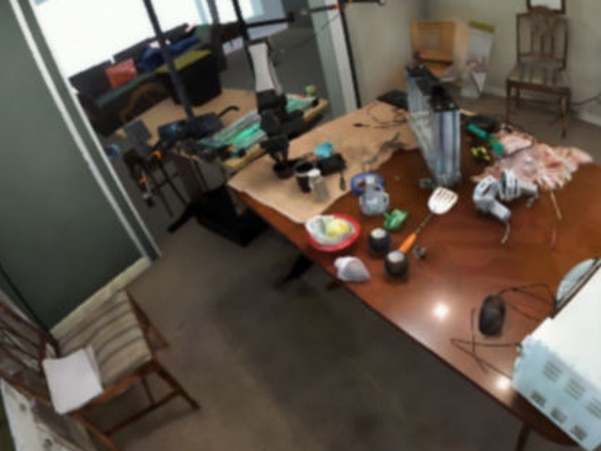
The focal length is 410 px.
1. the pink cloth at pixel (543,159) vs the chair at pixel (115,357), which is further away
The chair
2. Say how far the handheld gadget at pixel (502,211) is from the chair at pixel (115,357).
4.7ft
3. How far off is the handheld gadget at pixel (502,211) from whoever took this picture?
3.5ft
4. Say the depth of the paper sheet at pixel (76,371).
4.6ft
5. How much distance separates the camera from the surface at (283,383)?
5.6ft
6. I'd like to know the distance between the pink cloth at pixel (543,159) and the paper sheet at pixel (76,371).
6.3ft
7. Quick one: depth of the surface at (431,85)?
3.8ft
